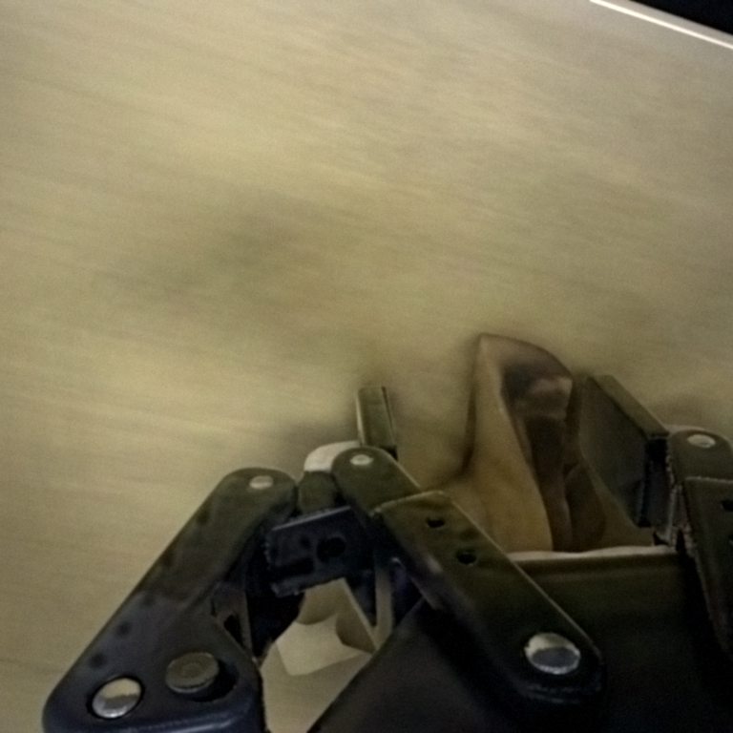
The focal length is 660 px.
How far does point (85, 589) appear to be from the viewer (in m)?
0.202

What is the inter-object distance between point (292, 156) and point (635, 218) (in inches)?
3.12

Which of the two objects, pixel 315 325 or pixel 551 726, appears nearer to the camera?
pixel 551 726

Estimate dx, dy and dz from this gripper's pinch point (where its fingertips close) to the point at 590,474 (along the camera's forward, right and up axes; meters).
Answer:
(0.014, 0.033, -0.019)

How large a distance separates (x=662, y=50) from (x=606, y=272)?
4.8 cm

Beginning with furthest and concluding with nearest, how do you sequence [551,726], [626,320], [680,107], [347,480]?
[626,320] → [680,107] → [347,480] → [551,726]

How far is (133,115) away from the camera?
0.138 meters

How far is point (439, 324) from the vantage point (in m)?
0.163

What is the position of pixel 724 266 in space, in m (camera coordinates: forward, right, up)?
(0.158, 0.086, 0.024)

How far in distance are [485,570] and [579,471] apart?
109 mm

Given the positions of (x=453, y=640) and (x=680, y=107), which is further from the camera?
(x=680, y=107)

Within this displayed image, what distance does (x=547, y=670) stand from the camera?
70mm

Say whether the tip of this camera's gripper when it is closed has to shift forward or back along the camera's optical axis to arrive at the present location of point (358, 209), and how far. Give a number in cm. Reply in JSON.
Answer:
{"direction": "back", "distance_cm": 2.5}

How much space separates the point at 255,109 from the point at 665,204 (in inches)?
3.70

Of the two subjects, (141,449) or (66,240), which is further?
(141,449)

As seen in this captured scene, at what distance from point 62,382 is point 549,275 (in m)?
0.124

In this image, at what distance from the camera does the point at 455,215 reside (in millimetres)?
150

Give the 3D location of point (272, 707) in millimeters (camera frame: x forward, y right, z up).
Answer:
(232, -33, -120)

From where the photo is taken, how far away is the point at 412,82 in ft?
0.448

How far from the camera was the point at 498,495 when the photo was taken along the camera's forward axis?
0.539ft

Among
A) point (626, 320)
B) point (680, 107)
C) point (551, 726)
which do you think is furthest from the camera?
point (626, 320)

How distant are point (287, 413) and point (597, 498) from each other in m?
0.093

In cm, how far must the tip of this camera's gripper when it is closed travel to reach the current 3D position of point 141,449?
9.2

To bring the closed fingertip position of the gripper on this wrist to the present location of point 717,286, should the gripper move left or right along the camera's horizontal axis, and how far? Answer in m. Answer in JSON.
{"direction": "right", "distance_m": 0.055}

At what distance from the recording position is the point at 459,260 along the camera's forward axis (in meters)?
0.155

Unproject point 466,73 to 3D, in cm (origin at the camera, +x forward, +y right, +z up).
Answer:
(13.6, 2.1, 6.0)

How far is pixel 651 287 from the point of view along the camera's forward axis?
16.0 cm
